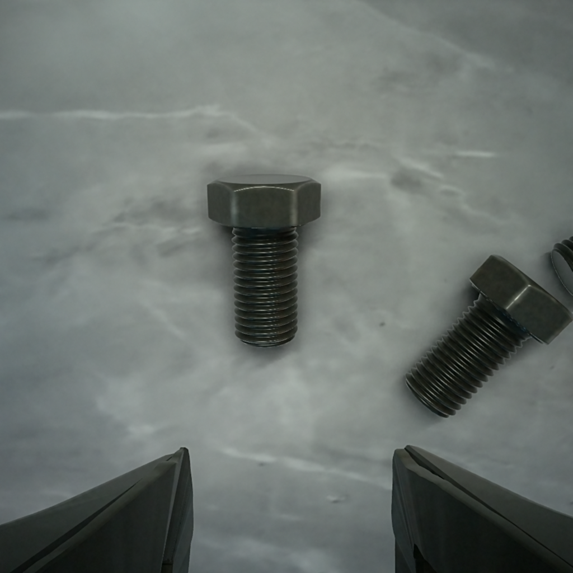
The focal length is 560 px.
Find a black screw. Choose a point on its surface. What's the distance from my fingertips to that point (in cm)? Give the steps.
Where the fingertips would meet: pixel (290, 496), depth ~ 8.3 cm
Black screw: pixel (256, 197), depth ~ 12.1 cm
Ahead = object depth - fingertip depth = 12.1 - 8.3 = 3.8 cm
Right of the fingertips ~ -0.7 cm
Down from the fingertips ~ -5.0 cm
Straight-line distance = sqrt(ahead**2 + right**2 + down**2) = sqrt(3.8**2 + (-0.7)**2 + (-5.0)**2) = 6.3 cm
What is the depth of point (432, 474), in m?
0.063
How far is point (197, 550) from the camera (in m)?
0.162
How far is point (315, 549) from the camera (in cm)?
16.3
